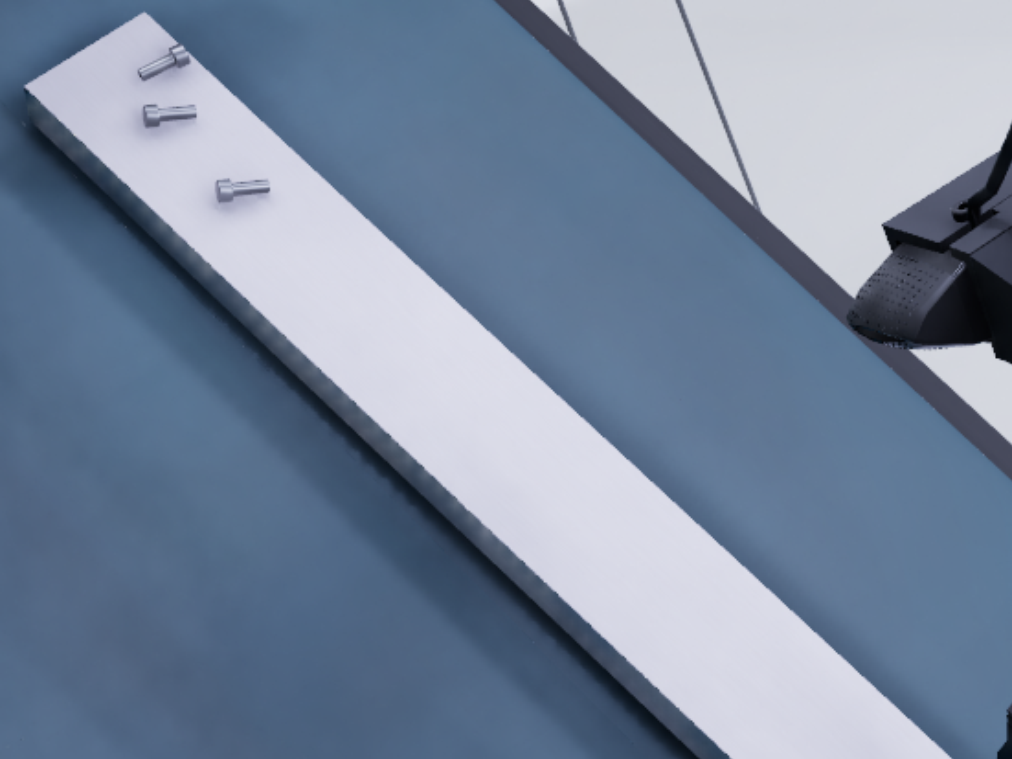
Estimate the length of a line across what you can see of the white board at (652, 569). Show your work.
Real size ≈ 4.7 cm
Edges: (582, 646), (695, 523)
Size in the image = √((695 - 582)² + (646 - 523)²) = 167 px
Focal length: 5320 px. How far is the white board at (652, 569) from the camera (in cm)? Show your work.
Distance = focal length × real size / size in the image = 5320 × 4.7 / 167 = 149.7 cm
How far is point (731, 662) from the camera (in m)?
1.441
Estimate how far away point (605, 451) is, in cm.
148.4
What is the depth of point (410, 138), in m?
1.572
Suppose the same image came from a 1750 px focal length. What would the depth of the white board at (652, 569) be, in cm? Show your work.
Distance = focal length × real size / size in the image = 1750 × 4.7 / 167 = 49.3 cm
